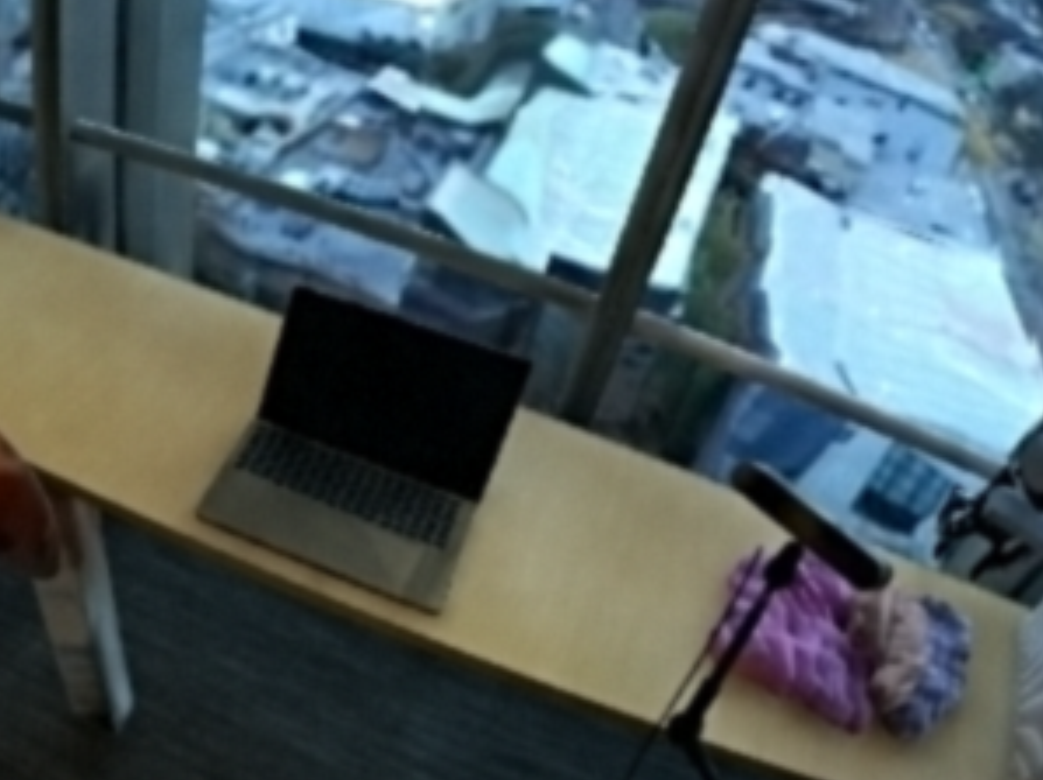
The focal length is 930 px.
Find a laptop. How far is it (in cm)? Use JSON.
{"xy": [400, 487], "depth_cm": 123.1}
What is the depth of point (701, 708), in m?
0.861
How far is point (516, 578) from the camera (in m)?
1.183
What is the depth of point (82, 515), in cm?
121.0
